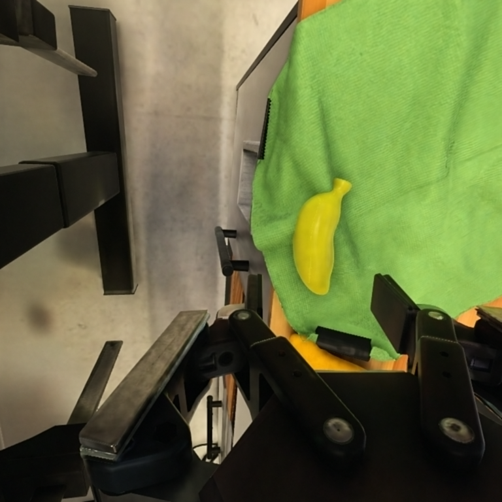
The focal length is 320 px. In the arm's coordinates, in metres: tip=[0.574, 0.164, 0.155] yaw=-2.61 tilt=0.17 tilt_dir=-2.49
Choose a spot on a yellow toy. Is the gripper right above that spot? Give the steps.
Yellow toy: pixel (319, 247)
Spot straight below the gripper: (277, 237)
Error right in the picture: about 0.027 m
Error up in the picture: about -0.003 m
Picture right, in the arm's axes = (cos(yaw), sin(yaw)) = (cos(-2.61), sin(-2.61)) = (-0.862, -0.507)
Picture up, in the arm's axes = (-sin(yaw), cos(yaw)) = (0.507, -0.862)
Move = error right * picture right + error up * picture up = 0.027 * (-0.862, -0.507) + (-0.003) * (0.507, -0.862) = (-0.025, -0.011) m
New position = tip + move = (0.574, 0.164) + (-0.025, -0.011) = (0.549, 0.153) m
Distance to move = sqrt((-0.025)^2 + (-0.011)^2) = 0.027 m
Lined up (within 0.02 m)? 0.027 >= 0.02, so no
